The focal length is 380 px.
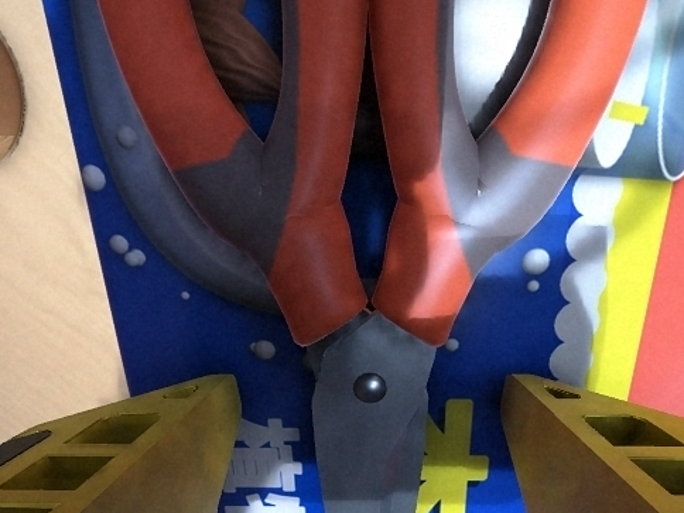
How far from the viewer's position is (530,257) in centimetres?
8.2

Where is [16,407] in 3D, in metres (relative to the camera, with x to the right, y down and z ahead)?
(-0.229, 0.108, 0.279)

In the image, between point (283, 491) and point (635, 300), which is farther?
point (283, 491)

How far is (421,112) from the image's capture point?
0.210 feet

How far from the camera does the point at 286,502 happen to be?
10.5 cm

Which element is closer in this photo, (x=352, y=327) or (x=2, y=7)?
(x=352, y=327)

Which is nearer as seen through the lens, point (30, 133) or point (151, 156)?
point (151, 156)

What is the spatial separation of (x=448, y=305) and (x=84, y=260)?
0.248m

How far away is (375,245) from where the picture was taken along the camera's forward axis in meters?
0.084

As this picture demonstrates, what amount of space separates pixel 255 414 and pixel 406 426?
0.039m

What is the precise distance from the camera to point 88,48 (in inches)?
3.08

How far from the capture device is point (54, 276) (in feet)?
0.816

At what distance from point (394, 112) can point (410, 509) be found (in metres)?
0.095

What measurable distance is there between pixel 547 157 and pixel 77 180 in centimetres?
25.4

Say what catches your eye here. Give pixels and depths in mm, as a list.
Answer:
- orange-handled scissors [595,33]: 58 mm

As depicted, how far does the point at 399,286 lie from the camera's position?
74mm

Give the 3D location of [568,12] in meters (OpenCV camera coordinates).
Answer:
(0.037, -0.039, 0.060)

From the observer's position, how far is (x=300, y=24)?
63 mm
